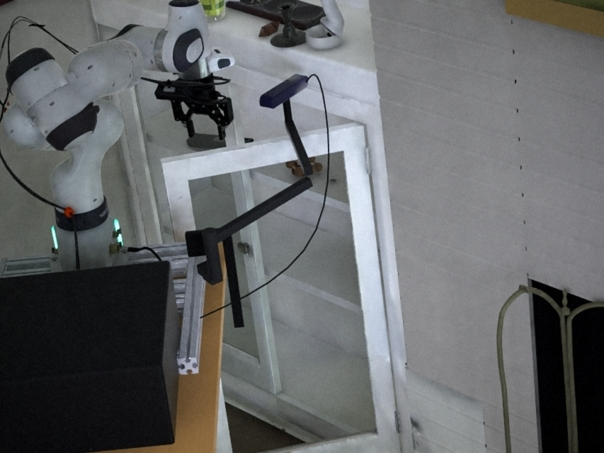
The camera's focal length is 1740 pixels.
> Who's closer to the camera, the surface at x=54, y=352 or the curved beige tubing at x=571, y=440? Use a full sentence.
In this photo, of the surface at x=54, y=352 and the curved beige tubing at x=571, y=440, the one closer to the camera is the surface at x=54, y=352.
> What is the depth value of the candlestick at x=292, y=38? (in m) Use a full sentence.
The candlestick at x=292, y=38 lies at roughly 4.23 meters from the camera.
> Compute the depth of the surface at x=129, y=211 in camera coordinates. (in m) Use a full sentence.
The surface at x=129, y=211 sits 5.04 meters from the camera.
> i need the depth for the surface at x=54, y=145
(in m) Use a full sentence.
From the lens, the surface at x=54, y=145 is about 3.48 meters away.
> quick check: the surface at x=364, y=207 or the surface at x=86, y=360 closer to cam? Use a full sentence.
Of the surface at x=364, y=207 and the surface at x=86, y=360, the lower depth value goes to the surface at x=86, y=360.
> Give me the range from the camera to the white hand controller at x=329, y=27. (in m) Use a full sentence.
The estimated depth of the white hand controller at x=329, y=27 from the camera is 4.16 meters.
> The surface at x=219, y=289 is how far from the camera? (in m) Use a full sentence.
The surface at x=219, y=289 sits 3.90 meters from the camera.
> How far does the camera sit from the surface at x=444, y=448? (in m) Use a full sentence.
As far as I can tell, the surface at x=444, y=448 is 4.41 meters from the camera.
